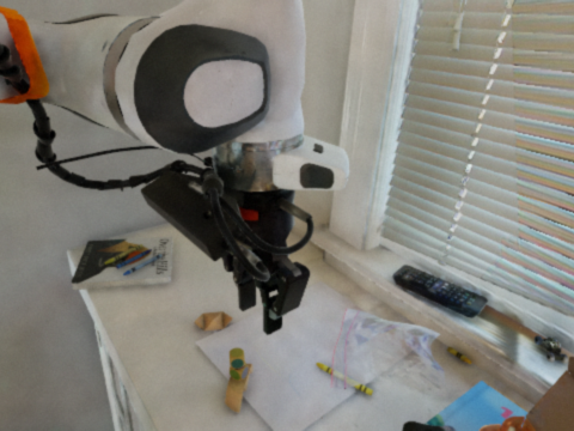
[request] What's the camera's distance to the block at pixel (x=220, y=323), in centimetres?
[reply] 70.1 centimeters, roughly.
[request] The remote control at pixel (x=455, y=301) vs the book at pixel (x=93, y=266), which is nearer the lens?
[reply] The closer one is the remote control.
[request] If I drew a straight line from the remote control at pixel (x=455, y=301) to the clear plastic bag at pixel (x=388, y=345), how long would it be, in centimetres?
[reply] 13.4 centimeters or so.
[request] How far apart, point to point, are the block at pixel (x=220, y=323) and the spot at pixel (x=83, y=128), in centimetres?
[reply] About 47.9 centimeters.
[request] Measured from the camera, is the clear plastic bag at pixel (x=388, y=345) farther than the spot at pixel (x=261, y=62)?
[reply] yes
[request] Say whether the spot at pixel (x=262, y=85) is located less than 59 centimeters from the camera that shot this.
[reply] yes
[request] Can you see whether the spot at pixel (x=463, y=371) or the spot at pixel (x=110, y=269) is farther from the camera?
[reply] It's the spot at pixel (x=110, y=269).
